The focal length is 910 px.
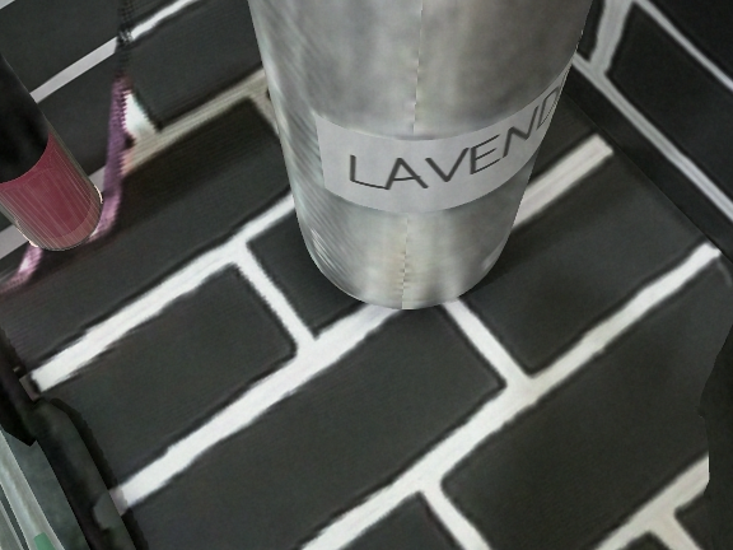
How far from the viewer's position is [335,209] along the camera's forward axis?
198mm

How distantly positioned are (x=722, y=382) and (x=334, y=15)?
0.238 ft

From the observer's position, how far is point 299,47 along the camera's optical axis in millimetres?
144

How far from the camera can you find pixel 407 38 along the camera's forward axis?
0.130m

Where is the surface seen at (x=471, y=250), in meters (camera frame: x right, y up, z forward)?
(0.025, 0.006, 0.217)

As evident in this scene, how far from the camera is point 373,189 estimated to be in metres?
0.179

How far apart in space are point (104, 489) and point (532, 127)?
144mm

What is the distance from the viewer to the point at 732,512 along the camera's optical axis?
0.294ft

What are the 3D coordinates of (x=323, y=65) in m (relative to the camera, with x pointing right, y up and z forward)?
(-0.007, 0.033, 0.144)

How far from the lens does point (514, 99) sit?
6.07 inches

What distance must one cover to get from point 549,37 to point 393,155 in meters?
0.036

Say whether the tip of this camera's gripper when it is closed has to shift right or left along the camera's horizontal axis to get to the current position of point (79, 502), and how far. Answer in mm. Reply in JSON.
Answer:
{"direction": "left", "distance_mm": 67}

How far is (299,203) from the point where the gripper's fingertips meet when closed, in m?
0.129

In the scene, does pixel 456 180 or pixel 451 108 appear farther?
pixel 456 180

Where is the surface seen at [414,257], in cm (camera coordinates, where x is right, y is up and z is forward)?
(1.1, 0.4, 21.1)

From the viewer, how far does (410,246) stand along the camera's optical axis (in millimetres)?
205

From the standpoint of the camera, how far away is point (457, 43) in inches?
5.18

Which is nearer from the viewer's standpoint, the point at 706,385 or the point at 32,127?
the point at 706,385

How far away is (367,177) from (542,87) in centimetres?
3.7

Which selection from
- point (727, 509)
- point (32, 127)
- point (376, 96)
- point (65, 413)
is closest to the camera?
point (727, 509)

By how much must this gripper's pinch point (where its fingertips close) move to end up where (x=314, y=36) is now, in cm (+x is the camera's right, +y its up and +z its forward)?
(0.0, 4.4, 4.5)

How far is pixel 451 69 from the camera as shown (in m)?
0.138

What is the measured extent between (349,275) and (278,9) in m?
0.104

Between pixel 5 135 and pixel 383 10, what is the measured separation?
0.116 metres

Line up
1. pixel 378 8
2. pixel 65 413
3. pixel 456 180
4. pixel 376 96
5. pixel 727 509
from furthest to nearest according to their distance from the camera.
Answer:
1. pixel 65 413
2. pixel 456 180
3. pixel 376 96
4. pixel 378 8
5. pixel 727 509

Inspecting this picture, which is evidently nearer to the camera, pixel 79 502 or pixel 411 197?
pixel 411 197

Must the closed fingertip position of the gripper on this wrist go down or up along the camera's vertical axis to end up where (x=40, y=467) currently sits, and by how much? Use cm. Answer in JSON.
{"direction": "down", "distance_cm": 4.3}
